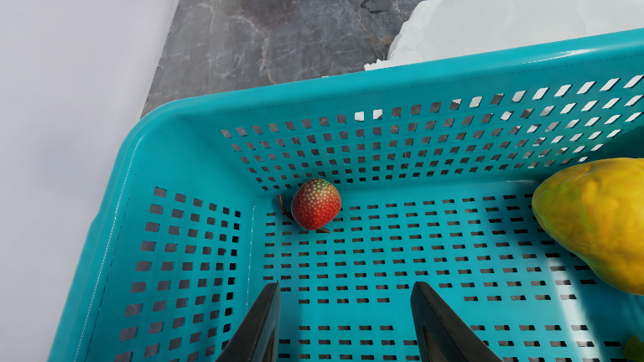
side offset from the fingertips to the teal plastic basket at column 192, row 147 = Left: 96 millimeters
end effector tip to the surface at column 619, row 80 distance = 172 millimeters
wrist-cam TCP alignment to the surface at column 643, row 85 = Right: 155 millimeters / up: 72 millimeters
the red speckled fruit at column 304, row 205 lateral offset from jaws = Left: 22 millimeters
lateral move to align with the surface at column 620, row 219 = Right: 147 millimeters
wrist frame vert delta from the gripper axis to the teal plastic basket = Up: 30 millimeters
